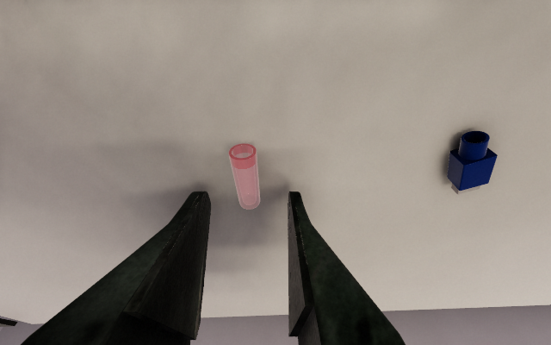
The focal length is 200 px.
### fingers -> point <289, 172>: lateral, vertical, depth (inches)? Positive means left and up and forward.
(-0.9, 0.9, 0.4)

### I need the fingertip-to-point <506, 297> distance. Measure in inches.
16.4

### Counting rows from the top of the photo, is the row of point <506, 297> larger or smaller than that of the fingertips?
larger

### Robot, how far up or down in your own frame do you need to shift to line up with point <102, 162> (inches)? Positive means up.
1.2

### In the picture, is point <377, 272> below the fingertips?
yes

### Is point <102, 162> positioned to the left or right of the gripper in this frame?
left

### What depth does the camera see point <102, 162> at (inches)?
4.4

